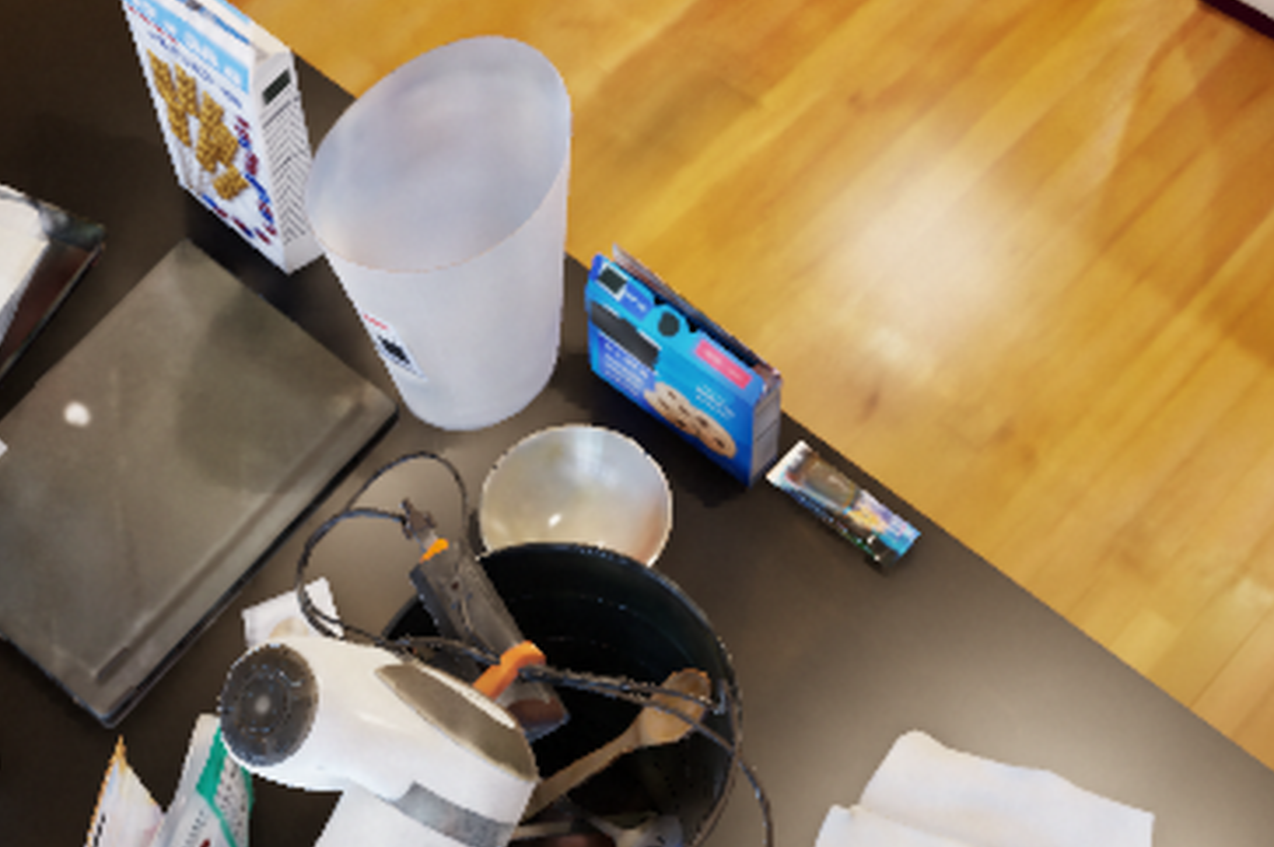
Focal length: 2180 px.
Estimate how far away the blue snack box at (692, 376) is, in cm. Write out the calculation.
Real size ≈ 21.1 cm
Opposite edges: (584, 291), (776, 442)
Size in pixels = √((776 − 584)² + (442 − 291)²) = 244 px
Depth = focal length × real size / size in pixels = 2180 × 21.1 / 244 = 188.5 cm
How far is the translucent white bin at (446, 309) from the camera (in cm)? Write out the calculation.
Real size ≈ 21.3 cm
Opposite edges: (312, 232), (566, 232)
Size in pixels = 566 − 312 = 254 px
Depth = focal length × real size / size in pixels = 2180 × 21.3 / 254 = 182.8 cm
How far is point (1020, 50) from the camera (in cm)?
314.2
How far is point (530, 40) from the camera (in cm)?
325.6
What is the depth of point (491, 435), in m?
1.989
